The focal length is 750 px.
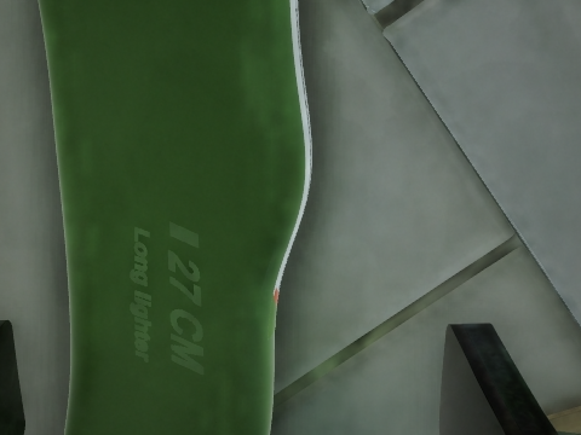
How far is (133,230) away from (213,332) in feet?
0.069

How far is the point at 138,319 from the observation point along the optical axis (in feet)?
0.394

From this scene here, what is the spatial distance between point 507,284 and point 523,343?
14 millimetres

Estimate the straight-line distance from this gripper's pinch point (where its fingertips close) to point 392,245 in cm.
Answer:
3.5

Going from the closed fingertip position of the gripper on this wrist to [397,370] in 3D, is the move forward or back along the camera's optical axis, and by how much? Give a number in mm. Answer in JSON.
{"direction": "forward", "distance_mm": 20}

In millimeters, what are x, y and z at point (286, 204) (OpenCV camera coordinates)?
(-1, -2, 116)

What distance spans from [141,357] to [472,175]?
6.7 cm

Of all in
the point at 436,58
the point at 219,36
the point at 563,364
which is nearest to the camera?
the point at 219,36

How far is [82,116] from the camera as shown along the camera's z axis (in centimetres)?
11.0

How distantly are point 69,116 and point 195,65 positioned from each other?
20 millimetres

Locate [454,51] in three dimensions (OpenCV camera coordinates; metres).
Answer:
(0.028, -0.028, 0.128)

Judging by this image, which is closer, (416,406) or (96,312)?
(96,312)

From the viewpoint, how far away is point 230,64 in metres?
0.107

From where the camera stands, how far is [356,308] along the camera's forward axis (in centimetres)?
14.5

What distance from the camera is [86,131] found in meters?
0.110

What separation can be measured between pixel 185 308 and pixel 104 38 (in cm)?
4.3

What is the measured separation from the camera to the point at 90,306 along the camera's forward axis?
12.0 cm

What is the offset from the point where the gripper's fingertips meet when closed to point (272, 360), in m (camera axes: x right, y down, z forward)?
(0.006, 0.002, 0.000)

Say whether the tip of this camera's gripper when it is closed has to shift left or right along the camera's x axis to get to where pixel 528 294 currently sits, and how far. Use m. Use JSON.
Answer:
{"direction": "right", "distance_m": 0.055}

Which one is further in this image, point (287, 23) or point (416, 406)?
point (416, 406)

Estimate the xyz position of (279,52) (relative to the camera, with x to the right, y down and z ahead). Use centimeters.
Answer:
(-0.2, -2.4, 10.8)

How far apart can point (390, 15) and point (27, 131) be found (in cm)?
6.6

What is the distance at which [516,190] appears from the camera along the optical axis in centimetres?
13.7

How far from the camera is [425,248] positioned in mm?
141

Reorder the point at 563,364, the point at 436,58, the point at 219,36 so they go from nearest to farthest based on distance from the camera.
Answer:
1. the point at 219,36
2. the point at 436,58
3. the point at 563,364

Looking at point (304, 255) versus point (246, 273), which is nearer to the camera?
point (246, 273)

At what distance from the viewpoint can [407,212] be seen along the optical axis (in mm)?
139
